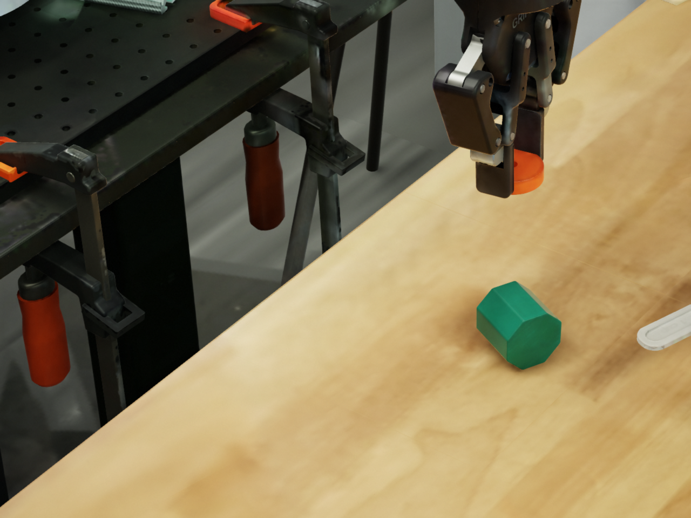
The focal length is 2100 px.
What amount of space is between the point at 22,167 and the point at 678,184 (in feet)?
1.433

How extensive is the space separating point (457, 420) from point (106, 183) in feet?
0.867

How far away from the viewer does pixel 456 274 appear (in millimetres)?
1338

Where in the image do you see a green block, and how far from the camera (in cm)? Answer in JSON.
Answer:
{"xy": [527, 335], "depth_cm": 124.2}

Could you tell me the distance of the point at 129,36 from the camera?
57.65 inches

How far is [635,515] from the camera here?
115.2 cm

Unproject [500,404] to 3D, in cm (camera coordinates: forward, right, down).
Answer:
(123.3, 9.1, 8.5)

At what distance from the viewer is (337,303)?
1317 mm

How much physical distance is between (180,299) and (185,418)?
300 mm

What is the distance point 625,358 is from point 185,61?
380 mm

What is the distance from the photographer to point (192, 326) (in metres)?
1.548

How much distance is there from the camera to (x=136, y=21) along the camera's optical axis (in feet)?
4.861

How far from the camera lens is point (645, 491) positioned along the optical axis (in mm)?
1168

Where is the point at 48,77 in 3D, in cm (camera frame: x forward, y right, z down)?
(142.5, -20.1, -12.3)

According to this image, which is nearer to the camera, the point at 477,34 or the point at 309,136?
the point at 477,34

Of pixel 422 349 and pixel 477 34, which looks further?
pixel 422 349

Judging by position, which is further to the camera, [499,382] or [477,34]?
[499,382]

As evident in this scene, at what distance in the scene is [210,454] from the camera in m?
1.205

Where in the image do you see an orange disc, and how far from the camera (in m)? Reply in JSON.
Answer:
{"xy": [523, 184], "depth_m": 1.228}

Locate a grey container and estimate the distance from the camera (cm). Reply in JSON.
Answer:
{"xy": [669, 328], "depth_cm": 119.7}
